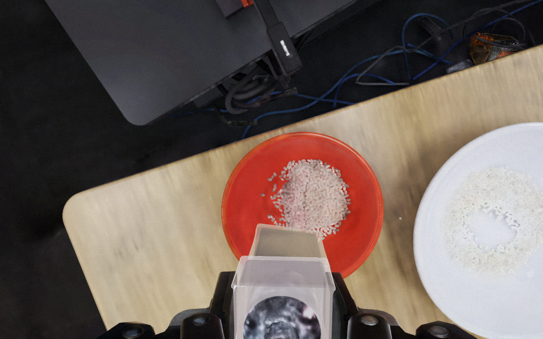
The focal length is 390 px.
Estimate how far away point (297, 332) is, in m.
0.14
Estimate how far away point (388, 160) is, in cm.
31.2
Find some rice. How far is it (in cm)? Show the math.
Location: (450, 222)
Opposite edges: (457, 210), (459, 253)
Apparent size = √((459 − 457)² + (253 − 210)²) = 43 px
Actual size ≈ 3.6 cm
Distance = focal length × actual size / apparent size = 390 × 3.6 / 43 = 32.7 cm
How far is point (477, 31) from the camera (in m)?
1.06
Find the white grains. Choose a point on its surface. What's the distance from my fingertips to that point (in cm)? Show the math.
Where the fingertips would meet: pixel (281, 293), depth ≈ 16.1 cm
White grains: pixel (338, 208), depth ≈ 29.7 cm
Ahead = object depth − fingertip depth = 29.7 − 16.1 = 13.6 cm
Right of the fingertips ≈ 4.7 cm
Down from the fingertips ≈ -2.2 cm
Distance = √(ahead² + right² + down²) = √(13.6² + 4.7² + (-2.2)²) = 14.6 cm
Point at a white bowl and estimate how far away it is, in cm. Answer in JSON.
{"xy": [475, 304], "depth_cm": 29.8}
